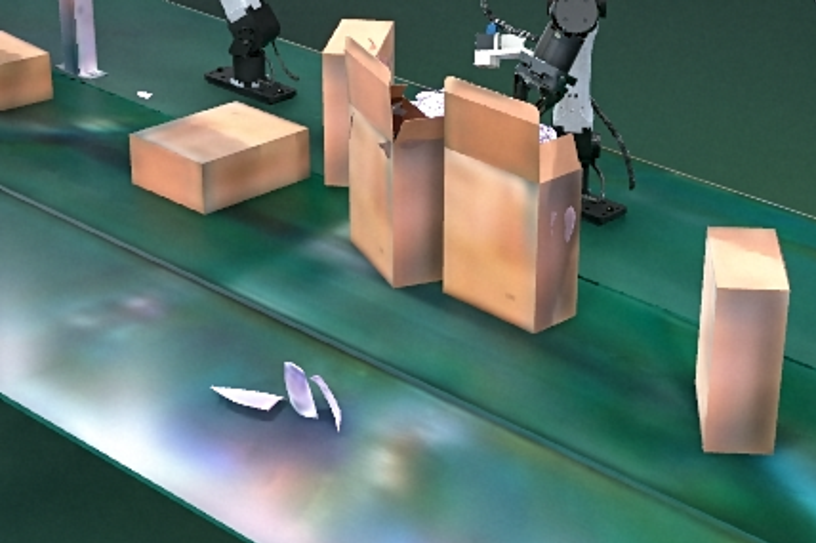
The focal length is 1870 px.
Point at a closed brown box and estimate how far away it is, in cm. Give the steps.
Pixel: (197, 168)
Opposite edges: (133, 184), (308, 130)
Size in the image = sqrt((308 - 133)^2 + (184 - 130)^2) = 183 px
Physical size: about 30.7 cm
Depth = focal length * physical size / size in the image = 1870 * 30.7 / 183 = 313.7 cm
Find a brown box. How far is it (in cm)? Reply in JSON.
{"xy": [393, 242], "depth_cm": 277.9}
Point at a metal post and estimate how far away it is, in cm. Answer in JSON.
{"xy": [82, 29], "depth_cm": 360.7}
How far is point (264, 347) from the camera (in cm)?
261.8
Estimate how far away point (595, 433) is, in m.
2.429
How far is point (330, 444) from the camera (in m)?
2.380
